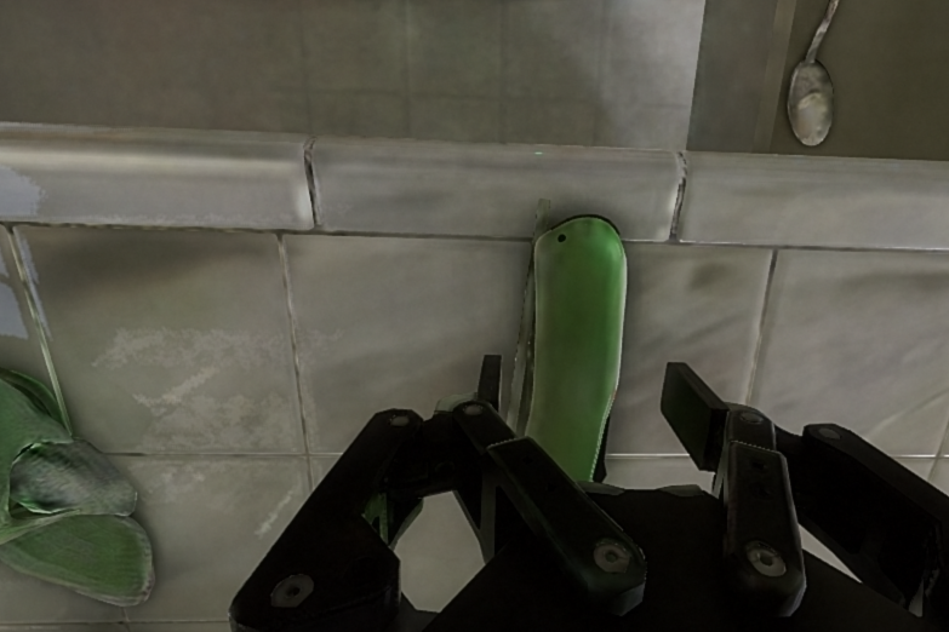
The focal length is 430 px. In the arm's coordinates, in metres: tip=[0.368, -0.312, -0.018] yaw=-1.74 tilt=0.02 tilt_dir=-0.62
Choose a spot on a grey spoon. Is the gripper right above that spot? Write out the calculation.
Grey spoon: pixel (810, 111)
Going straight down, the gripper lands at: (574, 361)
Offset right in the image ~ 0.216 m
Offset up in the image ~ 0.142 m
Image right, in the arm's axes = (cos(yaw), sin(yaw)) = (cos(-1.74), sin(-1.74)) = (-0.168, -0.986)
Image up, in the arm's axes = (-sin(yaw), cos(yaw)) = (0.986, -0.168)
Move = offset right * image right + offset up * image up = 0.216 * (-0.168, -0.986) + 0.142 * (0.986, -0.168) = (0.104, -0.237) m
New position = tip + move = (0.368, -0.312) + (0.104, -0.237) = (0.472, -0.549) m
Length of the move = sqrt(0.104**2 + (-0.237)**2) = 0.259 m
Lined up (within 0.02 m)? 0.259 >= 0.02, so no
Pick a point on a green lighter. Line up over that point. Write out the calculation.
Green lighter: pixel (565, 404)
Going straight down, the gripper lands at: (574, 361)
Offset right in the image ~ -0.002 m
Offset up in the image ~ -0.022 m
Image right, in the arm's axes = (cos(yaw), sin(yaw)) = (cos(-1.74), sin(-1.74)) = (-0.168, -0.986)
Image up, in the arm's axes = (-sin(yaw), cos(yaw)) = (0.986, -0.168)
Move = offset right * image right + offset up * image up = -0.002 * (-0.168, -0.986) + (-0.022) * (0.986, -0.168) = (-0.021, 0.006) m
New position = tip + move = (0.368, -0.312) + (-0.021, 0.006) = (0.347, -0.306) m
Length of the move = sqrt((-0.021)**2 + 0.006**2) = 0.022 m
Lined up to begin with (within 0.02 m)? 0.022 >= 0.02, so no
